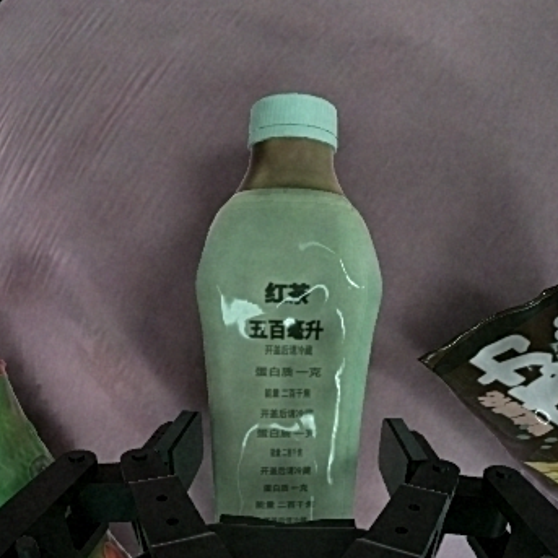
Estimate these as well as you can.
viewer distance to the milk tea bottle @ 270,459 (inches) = 4.4
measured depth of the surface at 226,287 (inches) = 4.2
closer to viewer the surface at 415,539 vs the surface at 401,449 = surface at 415,539
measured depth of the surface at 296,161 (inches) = 4.7
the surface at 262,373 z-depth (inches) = 4.3
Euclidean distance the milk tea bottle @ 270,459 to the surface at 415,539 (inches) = 2.3
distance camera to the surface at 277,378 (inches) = 4.3
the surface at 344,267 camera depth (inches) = 4.2
